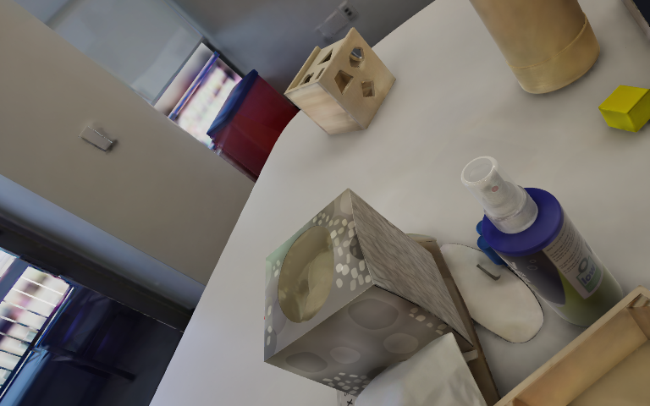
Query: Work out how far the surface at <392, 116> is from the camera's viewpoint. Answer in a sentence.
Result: Relative to the camera, the surface at <392, 116> sits at a depth of 73.0 centimetres.
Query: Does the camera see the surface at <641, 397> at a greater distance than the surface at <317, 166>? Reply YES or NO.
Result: NO
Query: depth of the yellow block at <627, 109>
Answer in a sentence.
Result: The camera's distance to the yellow block at <627, 109> comes out to 36.1 centimetres.
